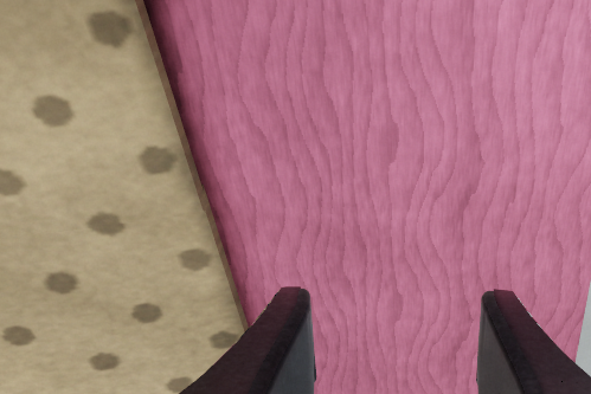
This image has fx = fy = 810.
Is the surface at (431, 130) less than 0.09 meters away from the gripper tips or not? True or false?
true
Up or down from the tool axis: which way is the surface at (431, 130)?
up
